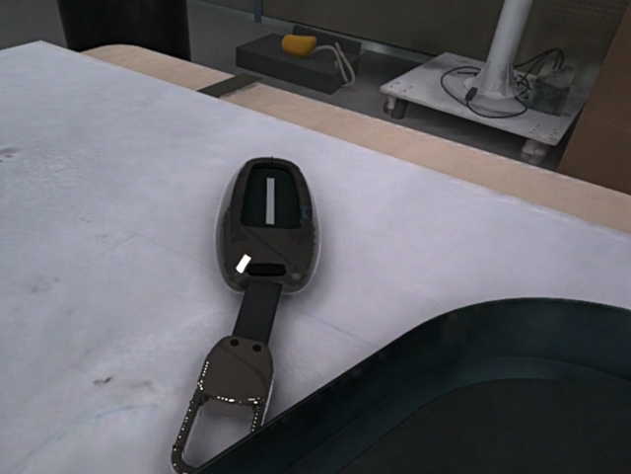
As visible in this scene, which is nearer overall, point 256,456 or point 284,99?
point 256,456

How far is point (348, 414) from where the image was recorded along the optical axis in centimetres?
13.8

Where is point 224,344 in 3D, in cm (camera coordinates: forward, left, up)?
(14.9, 2.8, -3.3)

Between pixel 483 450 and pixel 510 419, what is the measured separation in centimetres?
1.5

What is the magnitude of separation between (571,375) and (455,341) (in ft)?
0.146

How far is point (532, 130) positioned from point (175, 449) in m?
1.728

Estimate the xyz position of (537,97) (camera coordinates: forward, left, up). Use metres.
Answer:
(1.746, -0.800, 0.502)

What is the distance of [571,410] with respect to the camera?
152 millimetres

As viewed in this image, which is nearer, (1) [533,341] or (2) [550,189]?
(1) [533,341]

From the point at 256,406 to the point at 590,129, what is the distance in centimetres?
164.0

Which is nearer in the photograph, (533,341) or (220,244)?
(533,341)

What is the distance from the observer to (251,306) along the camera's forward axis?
16.4 cm

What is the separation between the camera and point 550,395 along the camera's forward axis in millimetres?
155

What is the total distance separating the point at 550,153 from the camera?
1.742 metres

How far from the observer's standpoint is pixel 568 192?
12.08 inches

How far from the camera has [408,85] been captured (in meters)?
1.866

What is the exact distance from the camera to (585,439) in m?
0.144

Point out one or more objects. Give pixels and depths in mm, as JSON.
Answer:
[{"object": "dark key fob", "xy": [285, 235], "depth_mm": 183}]
